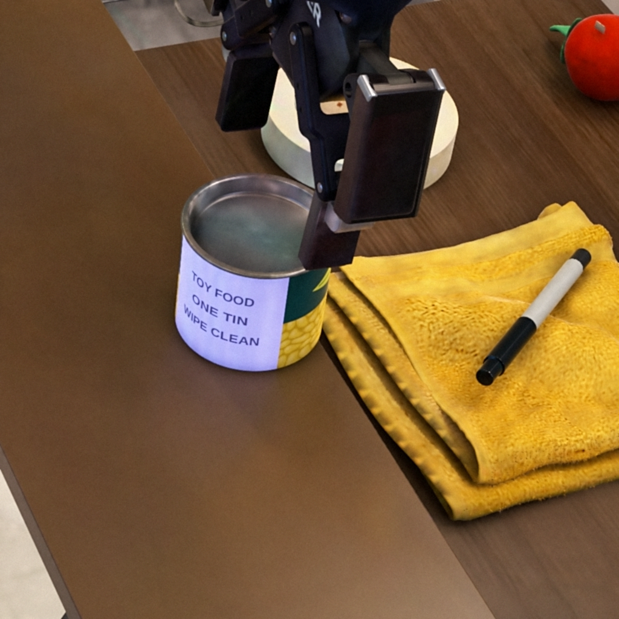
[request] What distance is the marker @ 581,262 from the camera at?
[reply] 109.2 centimeters
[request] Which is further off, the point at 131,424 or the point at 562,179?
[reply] the point at 562,179
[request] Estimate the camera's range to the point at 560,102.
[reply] 125.0 centimeters
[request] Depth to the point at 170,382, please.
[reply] 84.8 centimeters
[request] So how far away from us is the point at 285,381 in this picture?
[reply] 85.5 centimeters
